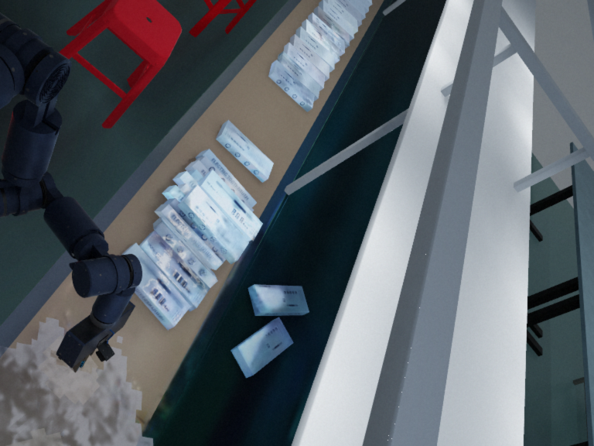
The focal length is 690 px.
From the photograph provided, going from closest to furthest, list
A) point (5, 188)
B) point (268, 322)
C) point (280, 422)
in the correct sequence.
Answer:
point (5, 188)
point (280, 422)
point (268, 322)

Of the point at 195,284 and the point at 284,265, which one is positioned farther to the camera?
the point at 284,265

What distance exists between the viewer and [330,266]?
2.435 metres

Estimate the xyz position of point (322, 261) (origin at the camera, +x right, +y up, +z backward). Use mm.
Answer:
(91, -134, -2415)

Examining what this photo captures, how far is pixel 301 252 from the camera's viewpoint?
2.344 meters

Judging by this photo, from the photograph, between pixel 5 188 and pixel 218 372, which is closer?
pixel 5 188

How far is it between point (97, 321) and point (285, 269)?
96.9cm

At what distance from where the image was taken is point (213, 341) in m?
1.872

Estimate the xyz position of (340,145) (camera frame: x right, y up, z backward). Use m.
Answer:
(0.182, 0.320, -2.871)

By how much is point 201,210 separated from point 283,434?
65.8 cm

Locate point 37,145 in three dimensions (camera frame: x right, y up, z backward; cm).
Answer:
(-45.2, 13.5, -120.2)

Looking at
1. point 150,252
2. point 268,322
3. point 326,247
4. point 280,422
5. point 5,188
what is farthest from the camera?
point 326,247

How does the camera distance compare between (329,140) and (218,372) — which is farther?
(329,140)

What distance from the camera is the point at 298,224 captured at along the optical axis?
240.0 centimetres

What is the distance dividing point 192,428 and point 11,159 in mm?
812

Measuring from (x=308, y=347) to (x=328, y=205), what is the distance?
63.9 cm

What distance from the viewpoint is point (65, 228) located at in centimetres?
128.5

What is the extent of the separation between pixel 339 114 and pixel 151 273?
1.467 metres

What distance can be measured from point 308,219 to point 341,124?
66.1cm

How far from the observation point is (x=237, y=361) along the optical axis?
1899 mm

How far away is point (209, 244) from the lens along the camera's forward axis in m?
1.902

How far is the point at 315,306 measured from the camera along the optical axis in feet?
7.450

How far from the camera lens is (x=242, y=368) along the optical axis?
1.898 m
